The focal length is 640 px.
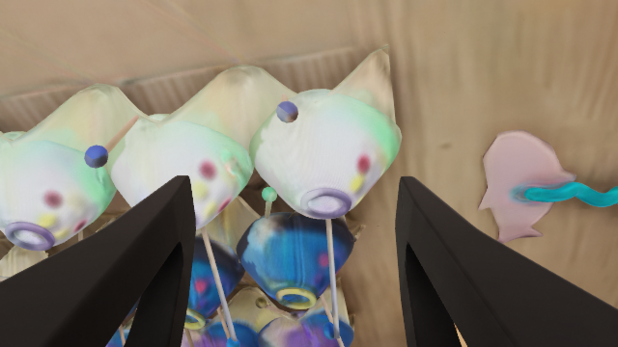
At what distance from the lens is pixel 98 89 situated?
207 millimetres

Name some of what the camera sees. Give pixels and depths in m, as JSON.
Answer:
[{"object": "pink fish cutout", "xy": [519, 174], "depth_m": 0.245}]

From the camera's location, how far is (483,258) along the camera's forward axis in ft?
0.291

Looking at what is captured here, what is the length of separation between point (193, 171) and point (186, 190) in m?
0.066

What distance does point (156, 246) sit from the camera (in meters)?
0.106

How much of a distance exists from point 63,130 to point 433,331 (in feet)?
0.460

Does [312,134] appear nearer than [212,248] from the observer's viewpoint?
Yes

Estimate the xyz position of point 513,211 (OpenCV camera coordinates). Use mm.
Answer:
(85, 16, 265)

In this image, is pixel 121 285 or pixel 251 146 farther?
pixel 251 146

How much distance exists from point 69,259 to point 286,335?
0.226m

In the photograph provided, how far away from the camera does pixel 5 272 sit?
10.93 inches

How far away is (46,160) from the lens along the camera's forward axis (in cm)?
20.0

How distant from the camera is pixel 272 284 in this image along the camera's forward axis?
9.41 inches

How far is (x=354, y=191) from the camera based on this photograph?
0.190 metres

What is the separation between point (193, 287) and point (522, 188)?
0.135 metres

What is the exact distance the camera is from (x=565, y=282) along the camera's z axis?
81 mm

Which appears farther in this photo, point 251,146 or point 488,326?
point 251,146

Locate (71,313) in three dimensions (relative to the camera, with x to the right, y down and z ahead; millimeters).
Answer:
(-27, 16, 73)
